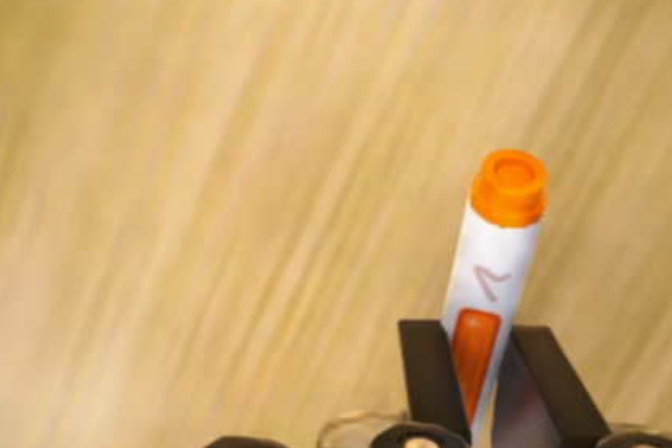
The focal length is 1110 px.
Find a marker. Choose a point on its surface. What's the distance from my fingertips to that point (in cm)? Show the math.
Where the fingertips would meet: at (467, 379), depth ≈ 17.1 cm
Marker: at (483, 297), depth ≈ 15.4 cm
Ahead = object depth − fingertip depth = 15.4 − 17.1 = -1.7 cm
Right of the fingertips ≈ 0.0 cm
Down from the fingertips ≈ -1.4 cm
Total distance = √(ahead² + right² + down²) = √((-1.7)² + 0.0² + (-1.4)²) = 2.2 cm
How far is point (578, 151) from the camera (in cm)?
25.2
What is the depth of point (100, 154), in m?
0.257
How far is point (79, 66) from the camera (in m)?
0.250
